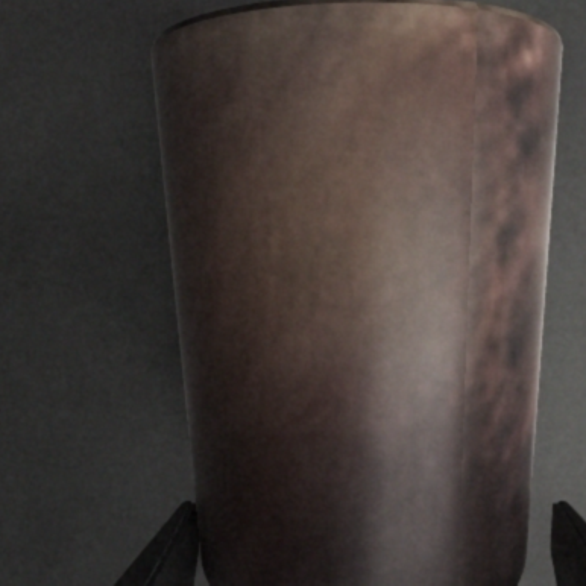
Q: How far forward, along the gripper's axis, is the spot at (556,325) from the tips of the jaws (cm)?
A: 5.0 centimetres more.
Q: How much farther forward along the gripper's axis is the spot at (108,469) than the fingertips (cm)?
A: 4.4 centimetres.
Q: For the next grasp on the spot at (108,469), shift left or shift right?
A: left
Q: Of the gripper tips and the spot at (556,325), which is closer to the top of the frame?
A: The spot at (556,325) is nearer the top of the frame than the gripper tips.
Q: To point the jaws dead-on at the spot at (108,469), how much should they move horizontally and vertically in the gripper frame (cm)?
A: The gripper should go 7.5 centimetres to the left and 1.1 centimetres down.
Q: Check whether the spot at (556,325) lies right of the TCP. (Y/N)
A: Y.
